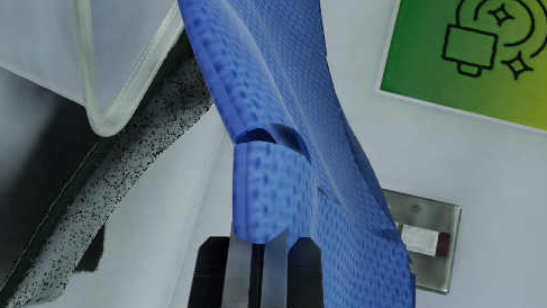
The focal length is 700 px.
Of the point at (379, 264) and the point at (274, 246), the shallower in depth is the point at (274, 246).
Between the point at (245, 127) and the point at (477, 38), the more distant from the lens is the point at (477, 38).
The camera is separated from the point at (126, 189) by 11.1 in.
From the camera's viewpoint, the closer of the point at (432, 228) and the point at (244, 214) is the point at (244, 214).
The point at (245, 127) lies at a distance from the point at (126, 189) of about 5.4 in.
